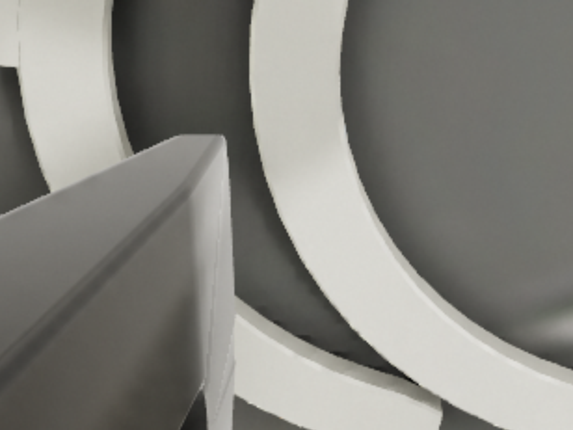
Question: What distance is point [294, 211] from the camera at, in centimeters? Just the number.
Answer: 9.9

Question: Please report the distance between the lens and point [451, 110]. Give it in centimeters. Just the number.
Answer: 9.8

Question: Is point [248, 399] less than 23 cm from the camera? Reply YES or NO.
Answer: YES

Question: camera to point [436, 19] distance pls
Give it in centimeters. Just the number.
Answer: 9.4

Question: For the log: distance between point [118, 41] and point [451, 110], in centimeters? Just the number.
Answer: 2.5

